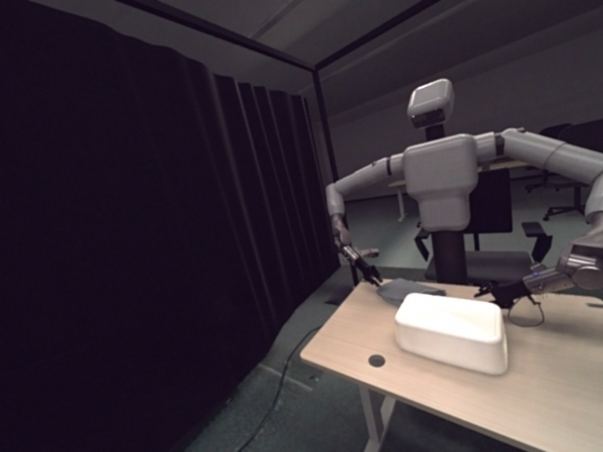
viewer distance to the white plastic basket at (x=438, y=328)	0.66 m
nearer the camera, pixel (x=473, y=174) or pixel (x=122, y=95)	pixel (x=473, y=174)
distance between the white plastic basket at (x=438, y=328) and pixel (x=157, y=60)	1.75 m
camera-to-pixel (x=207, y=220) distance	1.43 m
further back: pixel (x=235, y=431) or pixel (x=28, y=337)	pixel (x=235, y=431)
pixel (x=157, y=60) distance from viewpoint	1.26 m
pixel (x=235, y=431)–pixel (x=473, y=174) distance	1.67 m
